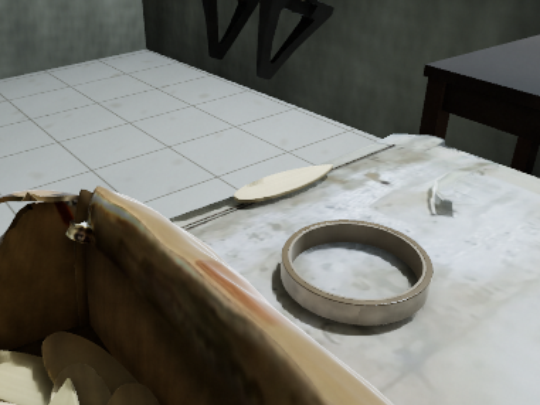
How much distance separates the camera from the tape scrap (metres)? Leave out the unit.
0.459

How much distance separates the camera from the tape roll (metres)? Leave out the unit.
0.404

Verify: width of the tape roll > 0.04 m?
yes

